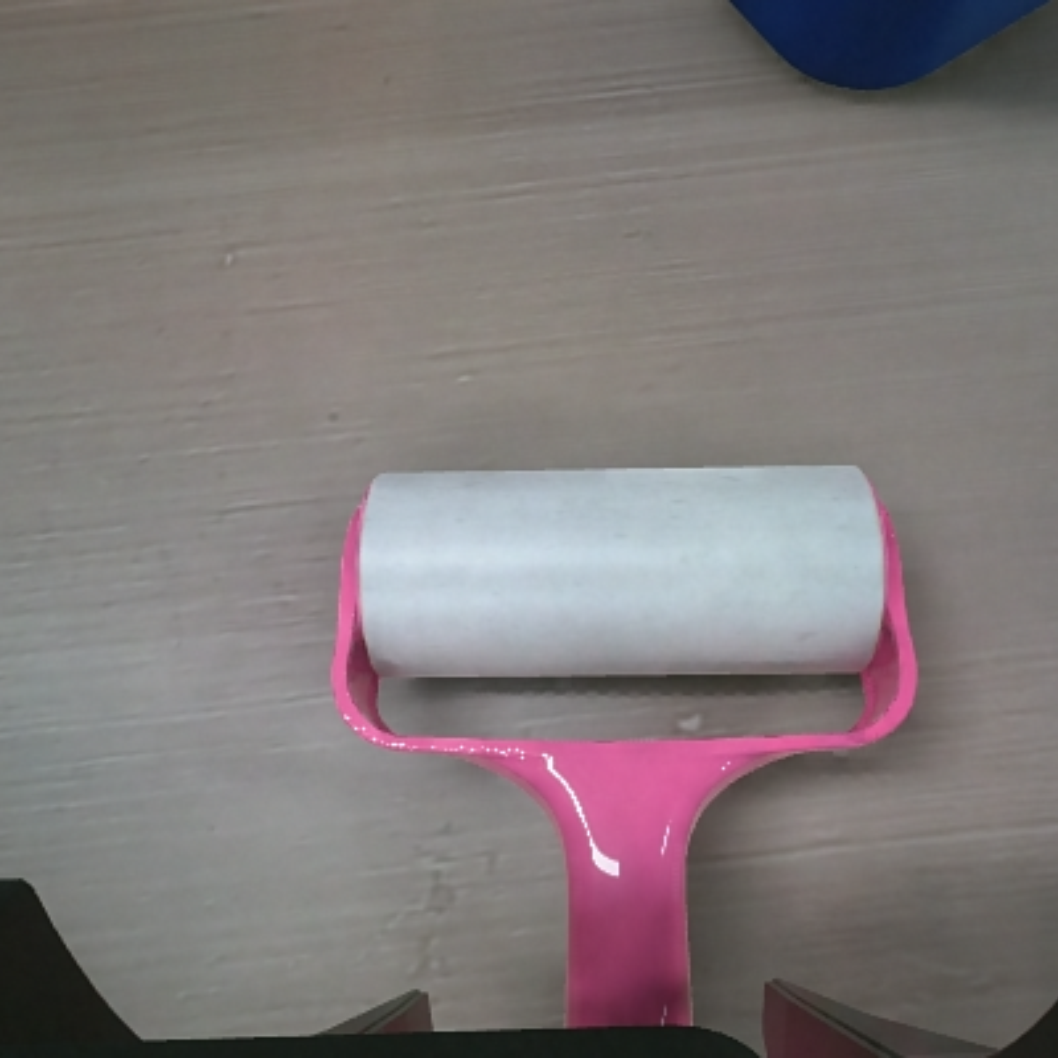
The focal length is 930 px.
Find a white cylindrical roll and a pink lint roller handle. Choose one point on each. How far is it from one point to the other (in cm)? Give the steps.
White cylindrical roll: at (628, 575), depth ≈ 17.5 cm
Pink lint roller handle: at (630, 868), depth ≈ 15.7 cm
Offset across the image ≈ 4.8 cm
Depth offset = 17.5 − 15.7 = 1.8 cm
Distance = √(offset across the image² + depth offset²) = √(4.8² + 1.8²) = 5.1 cm
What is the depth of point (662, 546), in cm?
17.5
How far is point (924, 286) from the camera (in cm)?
23.7
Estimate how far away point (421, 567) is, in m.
0.176
